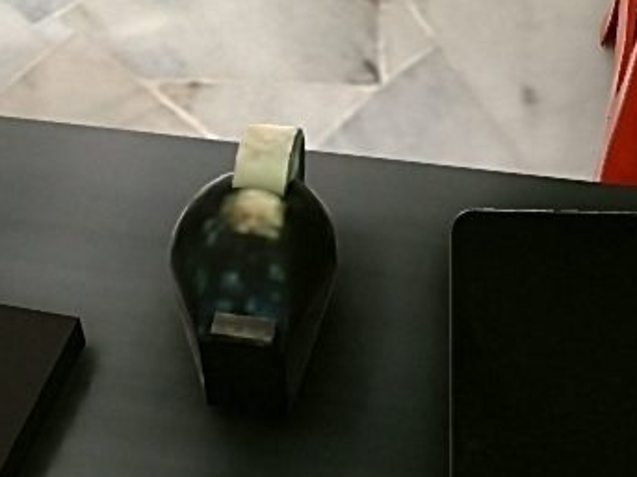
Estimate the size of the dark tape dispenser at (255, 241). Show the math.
Actual size ≈ 11.7 cm
Endpoints: (232, 408), (272, 126)
Size in pixels = sqrt((272 - 232)^2 + (408 - 126)^2) = 285 px
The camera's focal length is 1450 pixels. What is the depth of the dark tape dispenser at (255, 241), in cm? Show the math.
Depth = focal length * actual size / size in pixels = 1450 * 11.7 / 285 = 59.5 cm
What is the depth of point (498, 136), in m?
1.448
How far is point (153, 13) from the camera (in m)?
1.610
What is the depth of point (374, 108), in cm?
148.9
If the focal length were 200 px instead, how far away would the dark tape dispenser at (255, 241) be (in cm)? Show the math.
Depth = focal length * actual size / size in pixels = 200 * 11.7 / 285 = 8.2 cm
